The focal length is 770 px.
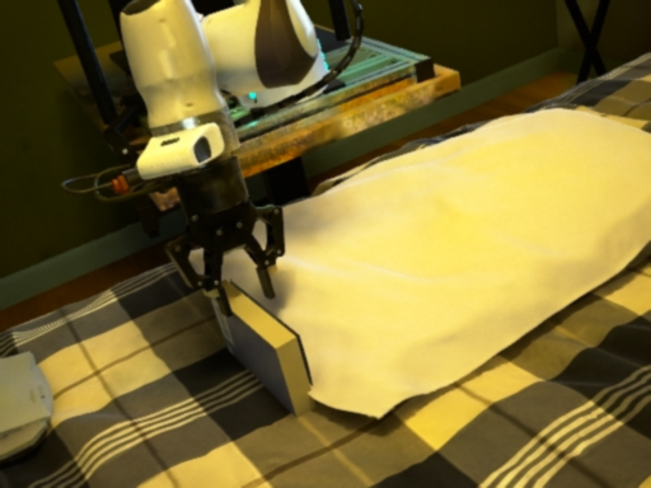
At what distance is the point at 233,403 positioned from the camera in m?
0.888

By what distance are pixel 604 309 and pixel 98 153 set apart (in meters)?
1.950

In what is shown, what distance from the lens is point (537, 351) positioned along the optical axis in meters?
0.868

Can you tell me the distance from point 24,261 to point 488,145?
6.139 ft

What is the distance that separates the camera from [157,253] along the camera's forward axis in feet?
8.605

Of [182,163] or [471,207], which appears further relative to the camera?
[471,207]

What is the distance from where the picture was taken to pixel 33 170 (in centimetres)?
241.4

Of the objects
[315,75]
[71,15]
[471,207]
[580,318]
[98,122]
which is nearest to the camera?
[580,318]

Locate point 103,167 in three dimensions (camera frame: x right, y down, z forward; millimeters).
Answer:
(-729, -253, 2515)

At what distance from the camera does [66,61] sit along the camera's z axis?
85.04 inches

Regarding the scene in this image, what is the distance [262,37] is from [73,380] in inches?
19.75

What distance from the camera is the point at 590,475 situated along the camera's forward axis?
700 mm

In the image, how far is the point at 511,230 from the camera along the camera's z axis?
0.946 m

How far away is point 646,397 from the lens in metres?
0.762

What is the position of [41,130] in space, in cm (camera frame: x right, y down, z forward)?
(-88.3, -35.4, 238.0)

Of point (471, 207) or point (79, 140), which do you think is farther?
point (79, 140)

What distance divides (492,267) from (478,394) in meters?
0.160
